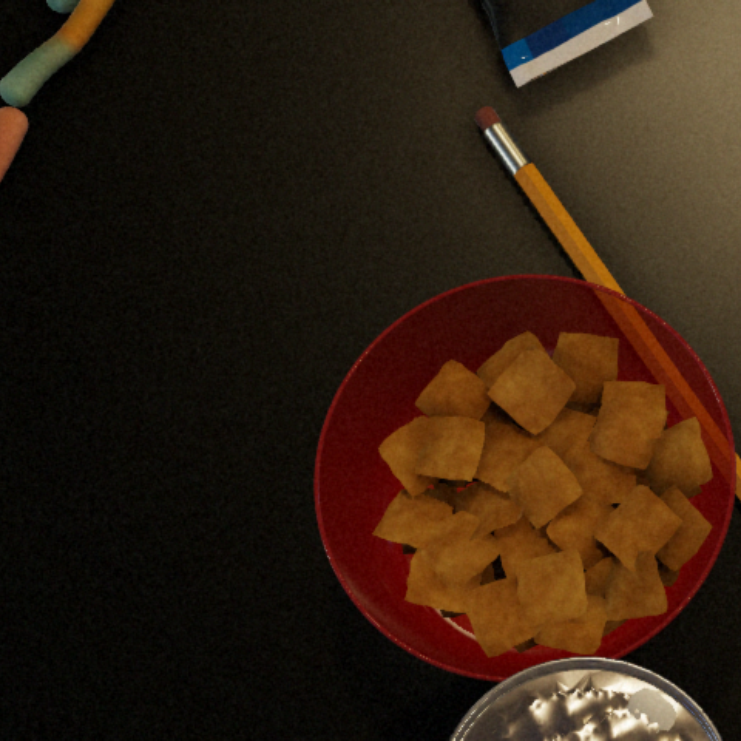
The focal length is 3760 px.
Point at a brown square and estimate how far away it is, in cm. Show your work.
Position in the image: (556, 482)
Endpoints: (521, 463), (561, 509)
Size in the image = √((561 − 521)² + (509 − 463)²) = 61 px
Real size ≈ 1.8 cm
Depth = focal length × real size / size in the image = 3760 × 1.8 / 61 = 111.0 cm
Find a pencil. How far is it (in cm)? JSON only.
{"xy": [490, 121], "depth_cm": 114.9}
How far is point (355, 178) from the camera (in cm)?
115.9
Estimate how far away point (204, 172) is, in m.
1.167
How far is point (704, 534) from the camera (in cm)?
108.1
